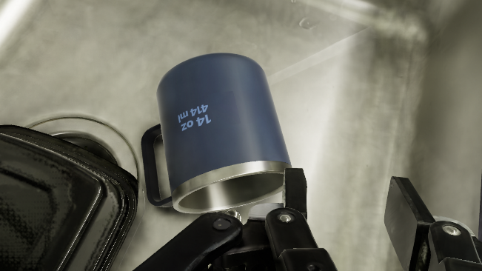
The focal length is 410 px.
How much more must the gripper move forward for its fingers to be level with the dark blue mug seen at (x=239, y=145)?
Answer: 9.9 cm
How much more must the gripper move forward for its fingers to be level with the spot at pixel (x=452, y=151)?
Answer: 11.9 cm
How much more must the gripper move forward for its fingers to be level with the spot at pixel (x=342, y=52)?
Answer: 26.8 cm
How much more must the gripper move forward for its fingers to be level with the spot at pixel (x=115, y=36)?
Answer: 23.8 cm
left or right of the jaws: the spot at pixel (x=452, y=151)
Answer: Right
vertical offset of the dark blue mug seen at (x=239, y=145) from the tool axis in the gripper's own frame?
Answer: 1.6 cm down
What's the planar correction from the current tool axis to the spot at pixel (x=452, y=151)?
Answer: 9.3 cm right / 2.7 cm down
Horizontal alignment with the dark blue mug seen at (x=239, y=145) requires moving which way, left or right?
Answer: Left
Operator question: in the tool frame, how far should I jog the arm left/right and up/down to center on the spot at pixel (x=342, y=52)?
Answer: 3.3 cm right / 2.2 cm up
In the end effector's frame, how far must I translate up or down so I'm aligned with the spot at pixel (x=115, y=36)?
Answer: 4.1 cm up
